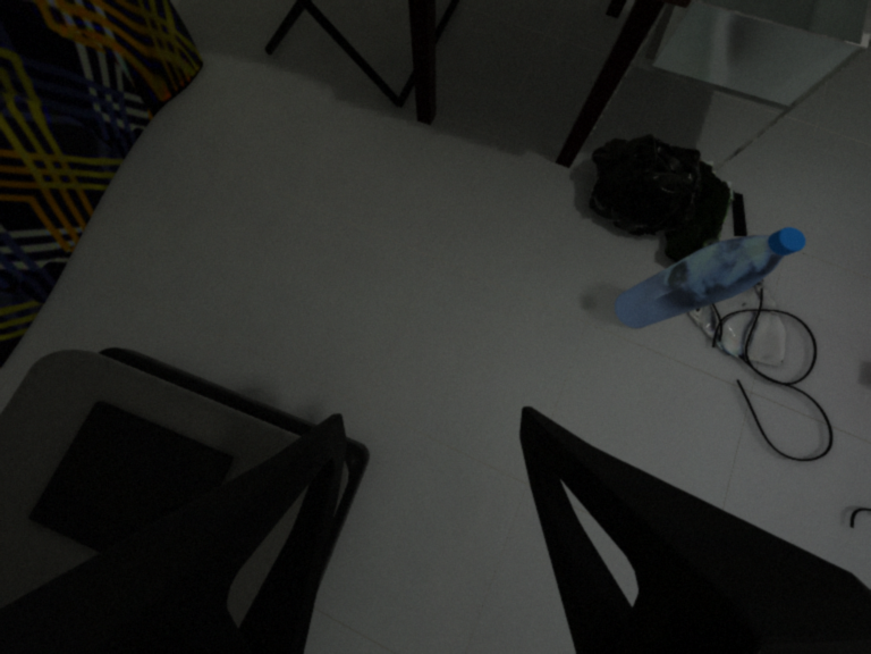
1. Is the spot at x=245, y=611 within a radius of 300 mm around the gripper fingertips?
No
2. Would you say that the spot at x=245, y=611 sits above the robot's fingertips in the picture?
No
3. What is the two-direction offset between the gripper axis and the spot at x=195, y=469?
Left by 291 mm, down by 245 mm
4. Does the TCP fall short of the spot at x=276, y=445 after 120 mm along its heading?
Yes
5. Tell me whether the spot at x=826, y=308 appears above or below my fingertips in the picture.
Above
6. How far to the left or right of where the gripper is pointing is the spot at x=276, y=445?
Left by 204 mm
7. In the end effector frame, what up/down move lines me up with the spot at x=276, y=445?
Down by 236 mm
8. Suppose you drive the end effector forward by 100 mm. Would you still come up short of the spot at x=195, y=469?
Yes
